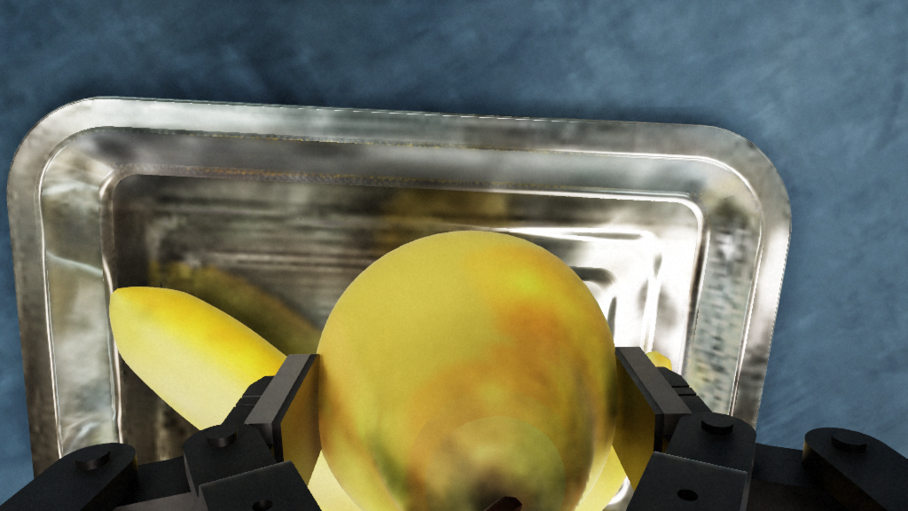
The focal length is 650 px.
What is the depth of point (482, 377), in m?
0.10
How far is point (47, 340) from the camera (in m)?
0.22
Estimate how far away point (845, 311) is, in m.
0.24
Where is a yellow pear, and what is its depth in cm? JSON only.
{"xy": [488, 366], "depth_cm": 10.7}
